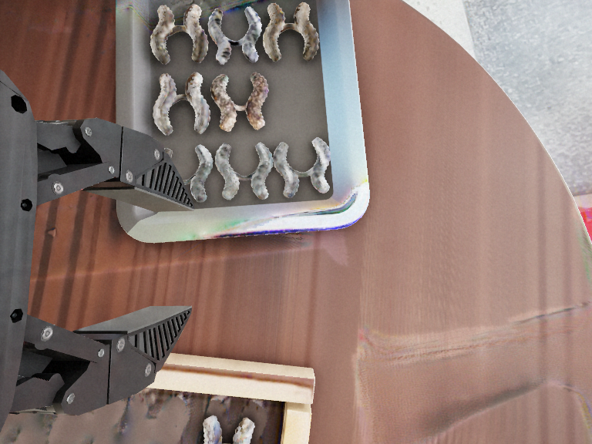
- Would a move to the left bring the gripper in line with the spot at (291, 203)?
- no
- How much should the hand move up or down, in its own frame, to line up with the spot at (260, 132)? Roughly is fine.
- up by 11 centimeters
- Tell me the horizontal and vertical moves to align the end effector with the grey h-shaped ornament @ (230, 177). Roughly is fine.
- right by 2 centimeters; up by 7 centimeters
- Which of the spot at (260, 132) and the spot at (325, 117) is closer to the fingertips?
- the spot at (260, 132)
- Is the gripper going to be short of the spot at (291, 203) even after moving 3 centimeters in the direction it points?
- yes
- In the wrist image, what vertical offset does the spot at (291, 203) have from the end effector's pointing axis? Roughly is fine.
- up by 5 centimeters
